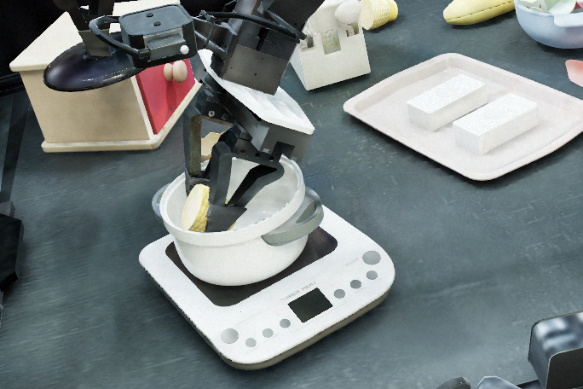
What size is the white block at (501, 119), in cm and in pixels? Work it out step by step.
Physical span ≈ 7.8 cm
Edges: (457, 143), (535, 102)
Span in the image = √((535 - 457)² + (143 - 102)²) = 88 px
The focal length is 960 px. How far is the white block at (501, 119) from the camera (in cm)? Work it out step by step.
Distance = focal length × physical span / span in the image = 960 × 7.8 / 88 = 85.1 cm
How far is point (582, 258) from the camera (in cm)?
71.8
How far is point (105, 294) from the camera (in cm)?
83.1
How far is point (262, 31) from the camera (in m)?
0.69
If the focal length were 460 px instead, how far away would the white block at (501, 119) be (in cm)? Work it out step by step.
Distance = focal length × physical span / span in the image = 460 × 7.8 / 88 = 40.8 cm
